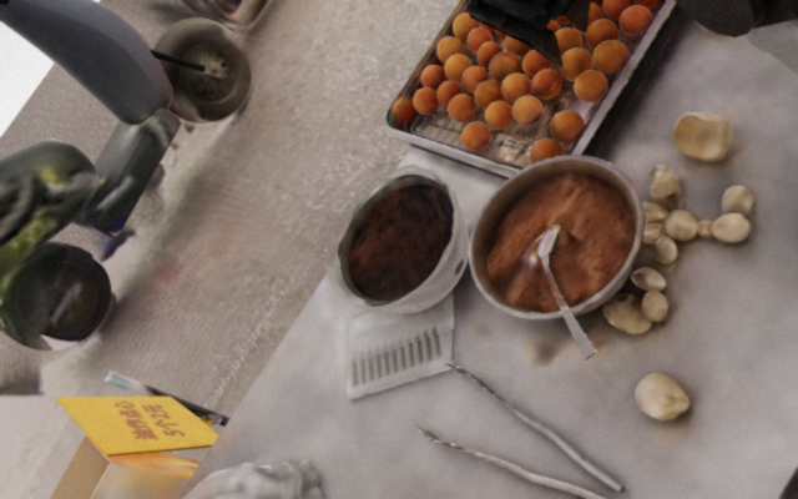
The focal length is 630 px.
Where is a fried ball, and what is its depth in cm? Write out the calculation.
Location: (552, 85)
Endpoints: (536, 94), (557, 73)
Apparent size = √((557 − 536)² + (94 − 73)²) = 30 px
Physical size ≈ 3.5 cm
Distance from the camera = focal length × physical size ÷ apparent size = 630 × 3.5 ÷ 30 = 73.5 cm
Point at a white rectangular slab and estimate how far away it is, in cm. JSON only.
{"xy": [410, 353], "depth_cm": 75.9}
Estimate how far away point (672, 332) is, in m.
0.602
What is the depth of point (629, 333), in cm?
62.5
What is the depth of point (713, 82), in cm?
69.0
